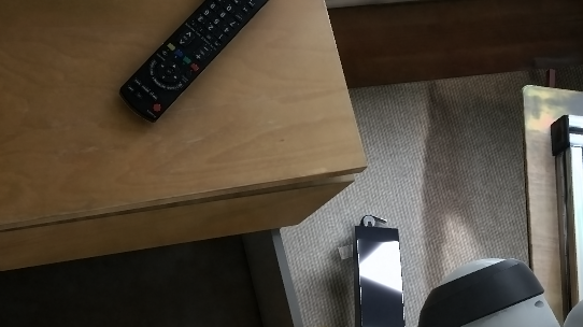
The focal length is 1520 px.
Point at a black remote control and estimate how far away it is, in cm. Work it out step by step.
Position in the image: (164, 90)
Edge pixels: (174, 31), (209, 63)
Apparent span = √((209 − 174)² + (63 − 31)²) = 47 px
Actual span ≈ 5.0 cm
Depth = focal length × actual span / apparent span = 1520 × 5.0 / 47 = 161.7 cm
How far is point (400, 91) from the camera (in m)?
2.559
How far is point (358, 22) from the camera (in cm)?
258.5
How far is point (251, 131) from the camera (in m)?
1.616
